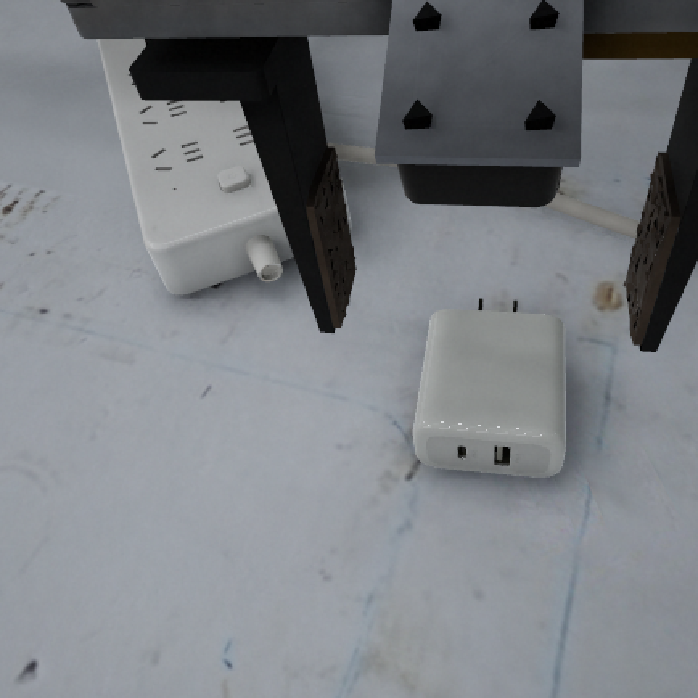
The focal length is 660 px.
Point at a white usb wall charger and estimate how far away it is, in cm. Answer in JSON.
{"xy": [502, 430], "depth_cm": 20.0}
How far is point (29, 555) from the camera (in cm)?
21.7
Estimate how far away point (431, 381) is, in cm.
21.4
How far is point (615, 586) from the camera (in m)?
0.194
